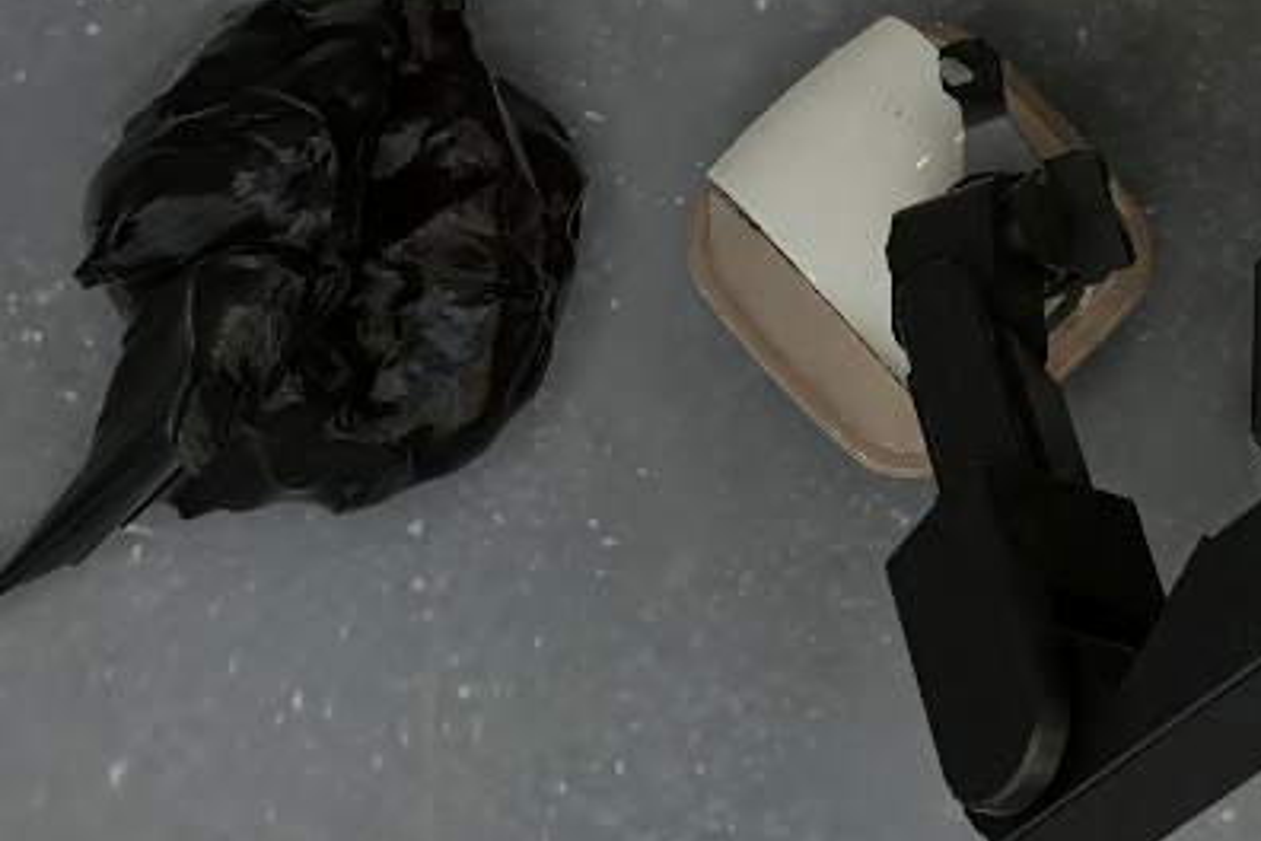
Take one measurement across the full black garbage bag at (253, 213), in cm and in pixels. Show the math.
True span ≈ 26.5 cm
Edges: (211, 31), (322, 505)
Span in pixels = sqrt((322 - 211)^2 + (505 - 31)^2) = 487 px
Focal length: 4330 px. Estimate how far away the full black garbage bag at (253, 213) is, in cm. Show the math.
Depth = focal length * true span / span in pixels = 4330 * 26.5 / 487 = 235.6 cm
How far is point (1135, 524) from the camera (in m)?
2.032
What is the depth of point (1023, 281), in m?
2.147
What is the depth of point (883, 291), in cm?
229.3
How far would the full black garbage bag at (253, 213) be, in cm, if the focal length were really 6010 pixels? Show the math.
Depth = focal length * true span / span in pixels = 6010 * 26.5 / 487 = 327.0 cm
